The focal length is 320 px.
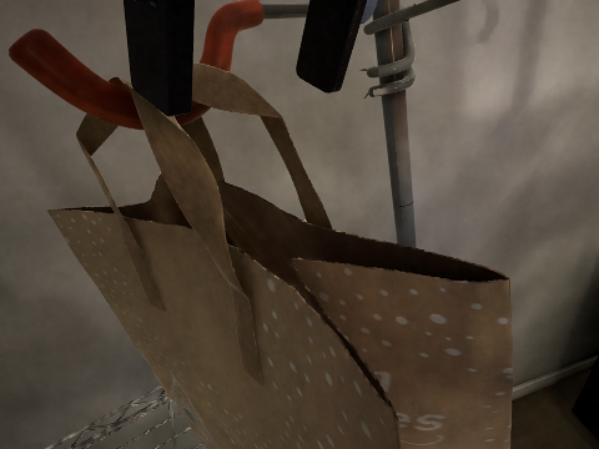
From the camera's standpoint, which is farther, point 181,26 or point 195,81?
point 195,81

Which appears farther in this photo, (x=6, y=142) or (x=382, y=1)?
(x=6, y=142)

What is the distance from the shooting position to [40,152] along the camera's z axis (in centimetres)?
44.6

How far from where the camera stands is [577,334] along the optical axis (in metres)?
1.113

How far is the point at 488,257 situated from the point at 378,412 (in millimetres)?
851

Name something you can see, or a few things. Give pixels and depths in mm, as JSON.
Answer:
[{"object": "wire rack", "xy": [82, 429], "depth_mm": 499}, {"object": "pole", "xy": [399, 31], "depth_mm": 335}, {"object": "brown gift bag", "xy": [326, 376], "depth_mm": 107}]

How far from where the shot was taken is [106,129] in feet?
0.599

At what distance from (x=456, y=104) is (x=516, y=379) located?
1.146 metres

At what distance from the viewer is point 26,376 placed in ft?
2.055

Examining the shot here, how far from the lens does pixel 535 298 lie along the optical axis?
0.939 metres

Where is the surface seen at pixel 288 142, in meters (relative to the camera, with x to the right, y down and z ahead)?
(-0.004, -0.032, 0.127)

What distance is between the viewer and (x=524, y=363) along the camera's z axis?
3.732 ft

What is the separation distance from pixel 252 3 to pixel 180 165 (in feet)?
0.389

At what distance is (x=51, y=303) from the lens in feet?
1.849

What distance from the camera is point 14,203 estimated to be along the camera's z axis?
470 millimetres

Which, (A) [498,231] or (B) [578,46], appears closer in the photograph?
(B) [578,46]

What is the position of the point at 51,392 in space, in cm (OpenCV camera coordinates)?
(-49.4, 33.6, 66.2)

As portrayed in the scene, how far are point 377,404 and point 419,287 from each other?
4.5cm
